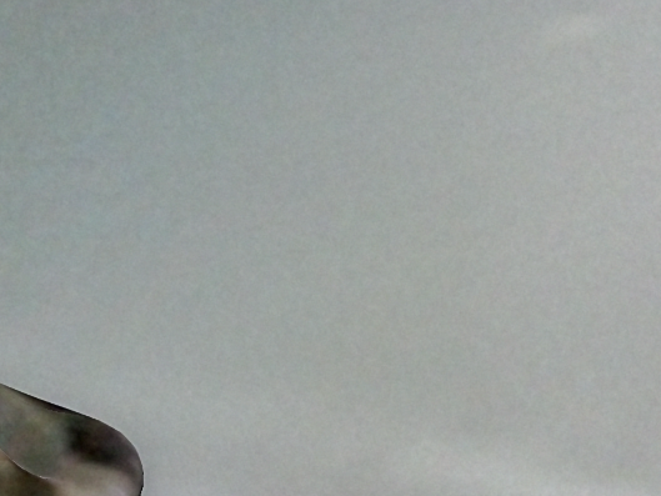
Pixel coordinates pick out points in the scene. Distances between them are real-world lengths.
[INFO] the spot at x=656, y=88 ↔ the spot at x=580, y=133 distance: 2.4 centimetres.
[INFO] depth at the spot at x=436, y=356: 99.8 centimetres.
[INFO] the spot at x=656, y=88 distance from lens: 107.6 centimetres.
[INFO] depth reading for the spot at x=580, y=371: 99.1 centimetres.
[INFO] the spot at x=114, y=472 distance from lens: 95.8 centimetres.
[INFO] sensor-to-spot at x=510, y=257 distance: 102.5 centimetres.
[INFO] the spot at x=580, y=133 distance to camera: 106.3 centimetres.
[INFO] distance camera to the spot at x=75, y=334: 101.0 centimetres.
